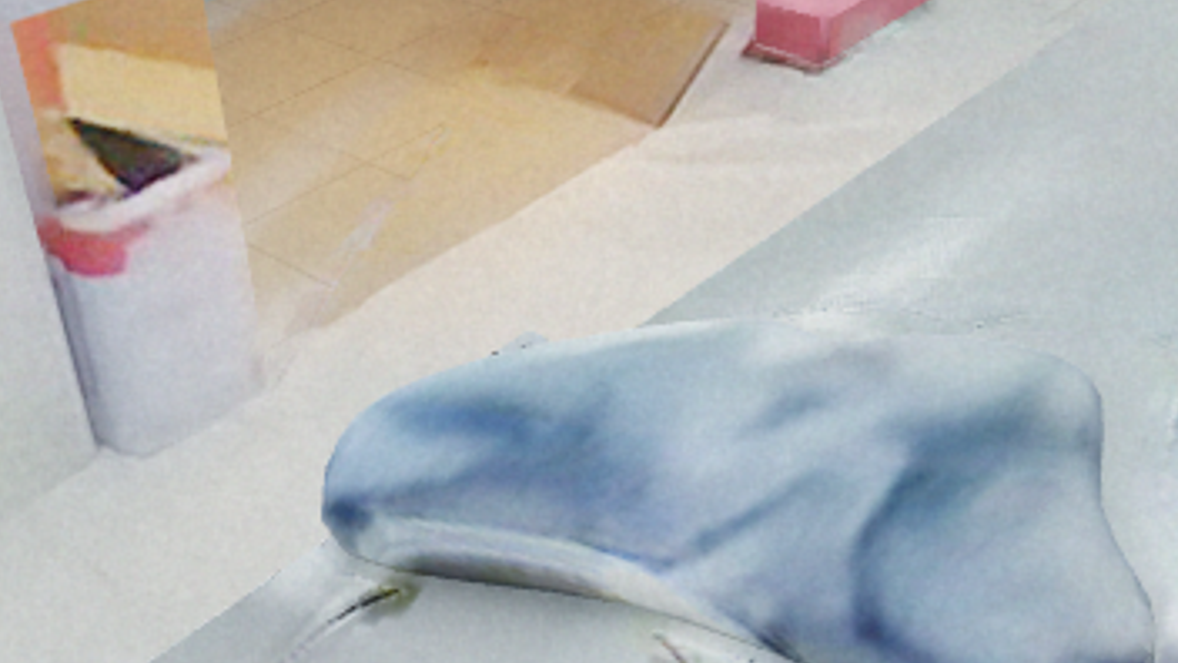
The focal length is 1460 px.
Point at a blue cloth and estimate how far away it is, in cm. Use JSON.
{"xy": [988, 570], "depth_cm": 39.6}
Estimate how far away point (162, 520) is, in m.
1.798
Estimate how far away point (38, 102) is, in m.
1.589
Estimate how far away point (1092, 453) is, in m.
0.437
